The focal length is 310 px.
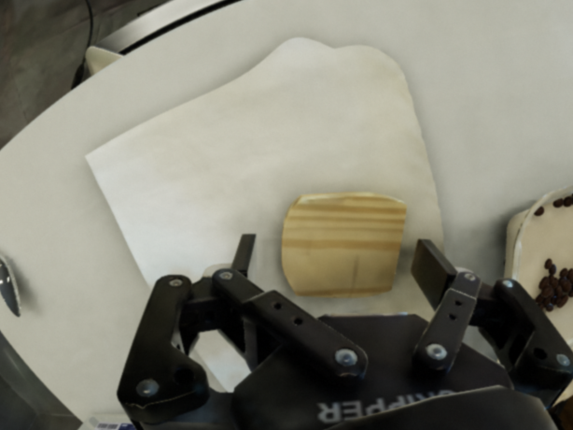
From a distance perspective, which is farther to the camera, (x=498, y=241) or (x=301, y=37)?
(x=498, y=241)

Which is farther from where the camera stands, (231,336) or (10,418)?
(10,418)

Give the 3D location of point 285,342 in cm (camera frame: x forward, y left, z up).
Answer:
(8.1, 0.0, -3.5)

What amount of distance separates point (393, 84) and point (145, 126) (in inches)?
5.13

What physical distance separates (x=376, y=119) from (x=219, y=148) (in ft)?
0.27

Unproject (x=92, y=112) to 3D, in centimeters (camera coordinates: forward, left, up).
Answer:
(14.9, 11.1, 6.0)

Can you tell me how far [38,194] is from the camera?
166 millimetres

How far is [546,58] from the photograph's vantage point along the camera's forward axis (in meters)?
0.13

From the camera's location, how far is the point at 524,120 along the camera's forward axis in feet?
0.49

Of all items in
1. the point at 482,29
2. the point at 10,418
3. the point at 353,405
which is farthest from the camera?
the point at 10,418

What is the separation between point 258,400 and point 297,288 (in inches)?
4.46

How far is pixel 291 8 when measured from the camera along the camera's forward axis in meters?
0.13

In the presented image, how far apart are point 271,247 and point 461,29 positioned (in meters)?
0.17

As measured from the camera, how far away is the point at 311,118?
0.15 m

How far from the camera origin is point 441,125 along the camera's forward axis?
154mm

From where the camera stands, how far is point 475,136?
0.15 meters

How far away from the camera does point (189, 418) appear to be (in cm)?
6.4
